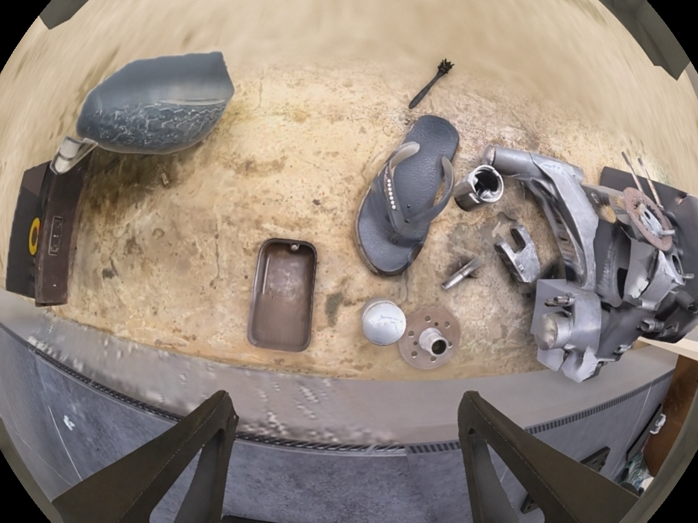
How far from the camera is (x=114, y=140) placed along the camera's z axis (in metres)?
0.28

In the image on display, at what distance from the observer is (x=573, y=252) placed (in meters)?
0.35

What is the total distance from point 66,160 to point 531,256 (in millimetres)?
731

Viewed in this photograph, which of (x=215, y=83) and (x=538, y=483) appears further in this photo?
(x=215, y=83)

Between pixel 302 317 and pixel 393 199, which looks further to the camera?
pixel 302 317

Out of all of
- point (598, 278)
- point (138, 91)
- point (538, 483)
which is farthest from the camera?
point (598, 278)

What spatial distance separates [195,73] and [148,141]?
13.6 centimetres

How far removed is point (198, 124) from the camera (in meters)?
0.30

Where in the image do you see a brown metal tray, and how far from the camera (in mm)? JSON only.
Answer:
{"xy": [273, 286], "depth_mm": 405}

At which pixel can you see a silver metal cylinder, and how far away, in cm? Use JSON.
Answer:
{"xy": [383, 315], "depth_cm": 34.4}

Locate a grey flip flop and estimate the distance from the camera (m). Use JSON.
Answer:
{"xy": [395, 233], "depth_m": 0.380}

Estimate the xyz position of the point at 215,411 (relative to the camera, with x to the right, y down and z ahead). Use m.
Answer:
(-0.044, 0.049, 0.073)

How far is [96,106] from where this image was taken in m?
0.22

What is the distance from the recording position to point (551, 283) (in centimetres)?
37.9

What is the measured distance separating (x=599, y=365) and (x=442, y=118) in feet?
1.71

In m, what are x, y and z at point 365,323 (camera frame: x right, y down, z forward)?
(0.022, 0.080, 0.346)

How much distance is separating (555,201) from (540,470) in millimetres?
468

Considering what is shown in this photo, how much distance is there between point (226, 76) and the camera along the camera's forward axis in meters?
0.26

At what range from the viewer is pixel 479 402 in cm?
7.8

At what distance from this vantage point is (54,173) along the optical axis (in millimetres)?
274

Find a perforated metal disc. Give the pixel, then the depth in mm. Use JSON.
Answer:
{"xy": [422, 330], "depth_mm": 408}
